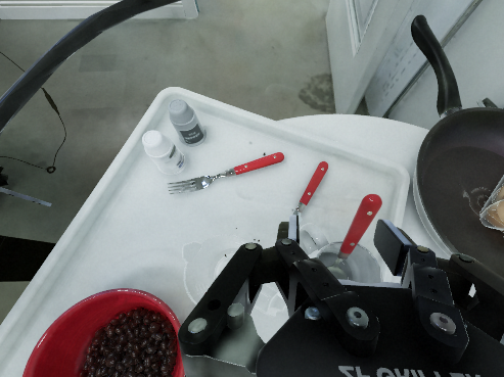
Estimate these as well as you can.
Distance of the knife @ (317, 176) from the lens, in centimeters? 37.3 cm
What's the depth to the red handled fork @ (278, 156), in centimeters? 37.8 cm
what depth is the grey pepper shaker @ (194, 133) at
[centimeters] 36.0 cm
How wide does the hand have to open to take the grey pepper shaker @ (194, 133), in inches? 1.5 in
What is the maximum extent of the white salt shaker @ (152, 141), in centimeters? 7.7 cm
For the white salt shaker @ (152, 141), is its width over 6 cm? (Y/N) N
